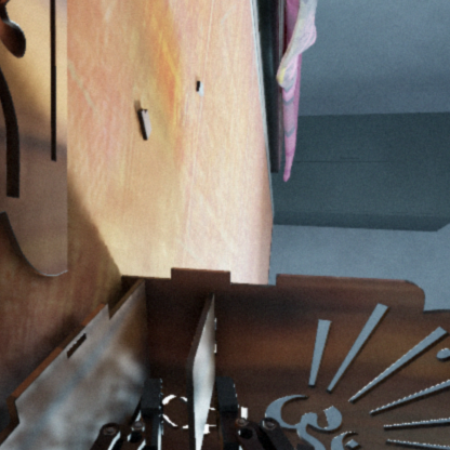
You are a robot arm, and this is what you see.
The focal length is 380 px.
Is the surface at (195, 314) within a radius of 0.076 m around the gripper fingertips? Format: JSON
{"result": true}

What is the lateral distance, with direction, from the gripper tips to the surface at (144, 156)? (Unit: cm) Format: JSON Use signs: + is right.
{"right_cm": -2.5}

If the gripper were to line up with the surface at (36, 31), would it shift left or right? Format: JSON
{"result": "left"}

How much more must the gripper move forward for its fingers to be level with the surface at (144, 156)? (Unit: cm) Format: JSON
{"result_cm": 10.6}

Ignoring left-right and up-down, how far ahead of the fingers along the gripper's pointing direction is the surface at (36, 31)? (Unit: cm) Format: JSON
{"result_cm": 1.0}

